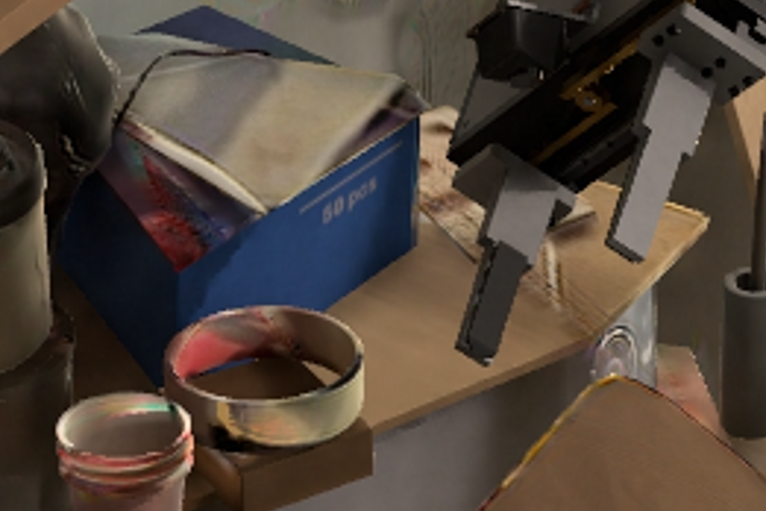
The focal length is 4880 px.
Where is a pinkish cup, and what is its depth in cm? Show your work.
Position in the image: (139, 433)
Edges: (70, 496), (181, 496)
Size in pixels = 181 - 70 = 111 px
Real size ≈ 4.0 cm
Distance = focal length · real size / size in pixels = 4880 · 4.0 / 111 = 175.9 cm
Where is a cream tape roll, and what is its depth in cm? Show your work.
Position in the image: (233, 339)
Edges: (164, 380), (363, 380)
Size in pixels = 363 - 164 = 199 px
Real size ≈ 7.4 cm
Distance = focal length · real size / size in pixels = 4880 · 7.4 / 199 = 181.5 cm
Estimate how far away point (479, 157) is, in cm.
171.4
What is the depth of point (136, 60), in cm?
195.6
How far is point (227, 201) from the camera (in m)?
1.879
